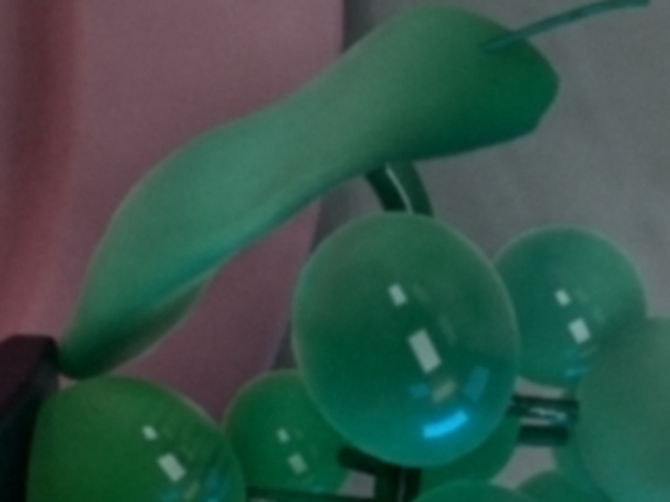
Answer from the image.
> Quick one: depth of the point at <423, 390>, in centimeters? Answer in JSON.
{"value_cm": 8.4}
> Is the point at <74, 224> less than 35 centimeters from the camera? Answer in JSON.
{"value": true}
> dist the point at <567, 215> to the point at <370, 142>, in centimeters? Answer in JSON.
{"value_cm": 7.3}
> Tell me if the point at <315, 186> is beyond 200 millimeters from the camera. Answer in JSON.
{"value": false}
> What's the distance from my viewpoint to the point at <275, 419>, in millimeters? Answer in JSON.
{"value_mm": 107}
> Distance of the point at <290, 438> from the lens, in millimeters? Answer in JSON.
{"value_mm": 106}
